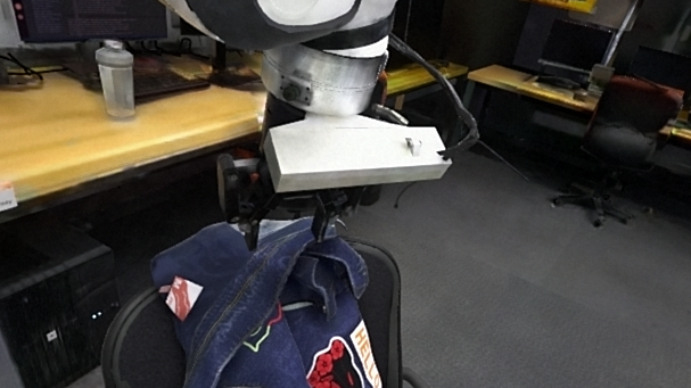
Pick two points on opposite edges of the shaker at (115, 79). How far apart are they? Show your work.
True span ~ 23.7 cm
Edge pixels: (113, 38), (117, 115)
Span in pixels = sqrt((117 - 113)**2 + (115 - 38)**2) = 77 px
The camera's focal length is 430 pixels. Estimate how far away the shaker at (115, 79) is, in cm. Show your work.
Depth = focal length * true span / span in pixels = 430 * 23.7 / 77 = 132.4 cm
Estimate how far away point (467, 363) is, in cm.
181.8
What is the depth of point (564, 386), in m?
1.81
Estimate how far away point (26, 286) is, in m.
1.15
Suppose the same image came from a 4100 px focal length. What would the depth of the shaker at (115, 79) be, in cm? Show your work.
Depth = focal length * true span / span in pixels = 4100 * 23.7 / 77 = 1261.9 cm
